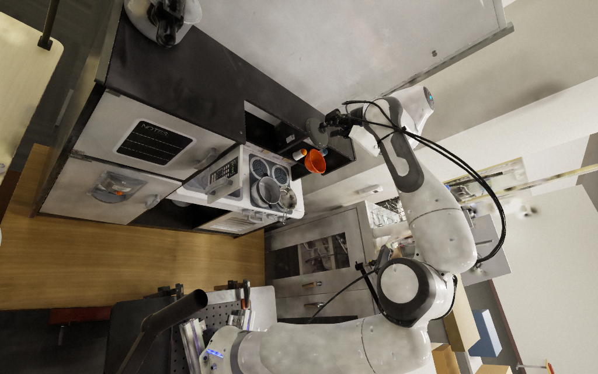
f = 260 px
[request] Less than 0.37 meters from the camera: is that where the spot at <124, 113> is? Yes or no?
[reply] No
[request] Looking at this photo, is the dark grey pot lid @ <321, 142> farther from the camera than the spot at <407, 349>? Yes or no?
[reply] Yes
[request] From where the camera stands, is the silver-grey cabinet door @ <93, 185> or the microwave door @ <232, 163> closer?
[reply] The microwave door
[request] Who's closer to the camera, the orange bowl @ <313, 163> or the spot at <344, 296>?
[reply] The orange bowl @ <313, 163>
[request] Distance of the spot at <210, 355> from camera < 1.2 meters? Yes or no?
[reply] Yes
